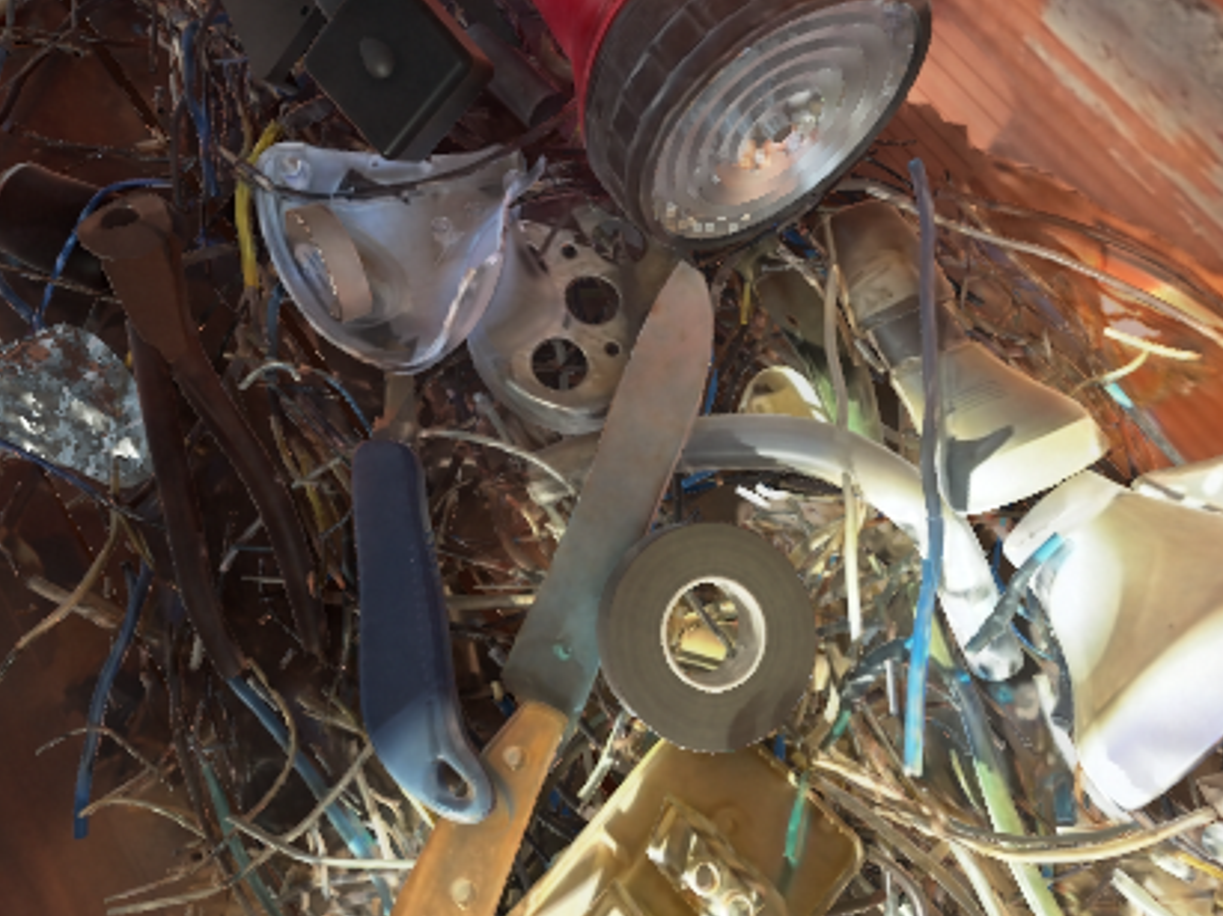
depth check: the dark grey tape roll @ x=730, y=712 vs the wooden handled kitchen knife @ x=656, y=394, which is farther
wooden handled kitchen knife
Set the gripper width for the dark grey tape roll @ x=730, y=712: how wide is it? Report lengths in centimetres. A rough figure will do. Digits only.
7
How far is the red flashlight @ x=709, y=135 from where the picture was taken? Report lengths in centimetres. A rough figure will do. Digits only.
24
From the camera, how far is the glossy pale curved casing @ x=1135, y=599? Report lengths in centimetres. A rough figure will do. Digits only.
24
